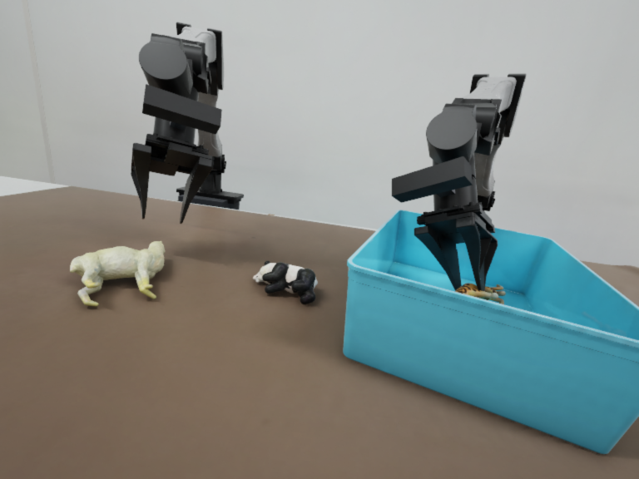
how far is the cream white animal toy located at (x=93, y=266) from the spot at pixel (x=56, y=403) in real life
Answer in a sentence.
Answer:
It comes to 17.3 centimeters.
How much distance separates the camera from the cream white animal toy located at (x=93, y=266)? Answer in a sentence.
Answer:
The cream white animal toy located at (x=93, y=266) sits about 34.9 centimeters away.
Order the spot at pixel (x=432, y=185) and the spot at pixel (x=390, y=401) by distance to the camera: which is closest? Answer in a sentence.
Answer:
The spot at pixel (x=390, y=401) sits closer.
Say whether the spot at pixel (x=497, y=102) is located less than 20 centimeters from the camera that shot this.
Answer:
No
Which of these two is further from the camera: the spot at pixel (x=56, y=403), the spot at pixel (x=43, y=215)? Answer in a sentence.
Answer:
The spot at pixel (x=43, y=215) is the farther one.
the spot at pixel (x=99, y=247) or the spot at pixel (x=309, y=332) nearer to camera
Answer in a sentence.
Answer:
The spot at pixel (x=309, y=332) is in front.
